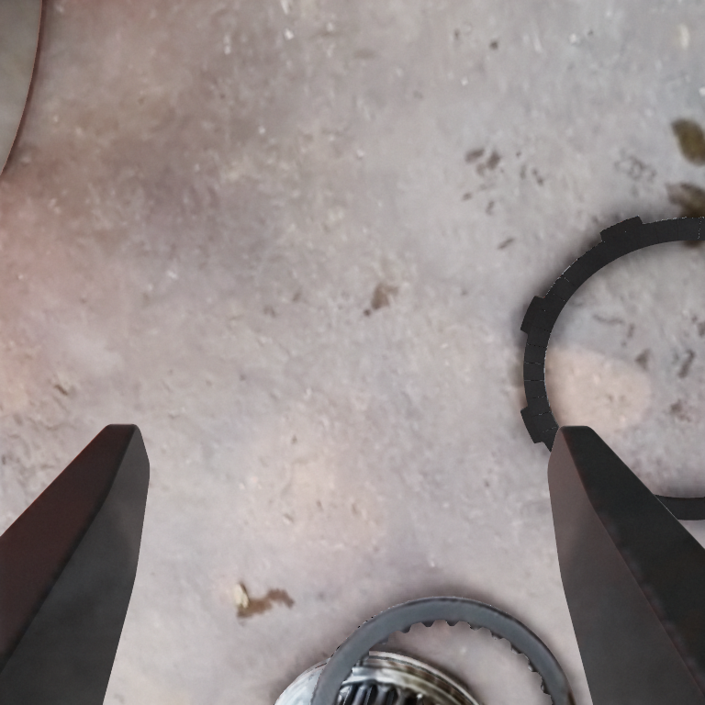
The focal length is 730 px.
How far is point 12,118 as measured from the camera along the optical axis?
30.9 cm

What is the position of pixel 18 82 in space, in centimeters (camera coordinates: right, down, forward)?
(-13.7, -11.1, 30.2)

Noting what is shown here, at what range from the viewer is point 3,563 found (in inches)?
3.06

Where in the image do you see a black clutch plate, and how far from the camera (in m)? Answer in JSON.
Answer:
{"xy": [544, 427], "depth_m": 0.292}

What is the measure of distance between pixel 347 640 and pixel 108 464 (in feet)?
0.78

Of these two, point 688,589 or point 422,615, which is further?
point 422,615

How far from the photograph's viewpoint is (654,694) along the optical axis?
75mm

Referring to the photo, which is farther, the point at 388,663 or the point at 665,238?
the point at 388,663

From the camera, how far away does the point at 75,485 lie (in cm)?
8.8

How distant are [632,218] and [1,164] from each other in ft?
0.86

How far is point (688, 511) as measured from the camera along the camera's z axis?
28.1cm

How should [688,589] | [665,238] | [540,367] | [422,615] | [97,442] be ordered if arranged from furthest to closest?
[422,615], [540,367], [665,238], [97,442], [688,589]

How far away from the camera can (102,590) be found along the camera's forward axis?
8.8cm

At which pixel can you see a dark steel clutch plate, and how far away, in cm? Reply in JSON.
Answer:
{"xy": [357, 649], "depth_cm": 30.4}

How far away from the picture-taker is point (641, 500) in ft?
0.28

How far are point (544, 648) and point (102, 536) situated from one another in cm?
27.0

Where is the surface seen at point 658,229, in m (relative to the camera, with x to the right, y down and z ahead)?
(0.110, -0.044, 0.264)

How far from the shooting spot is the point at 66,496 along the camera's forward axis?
0.09m
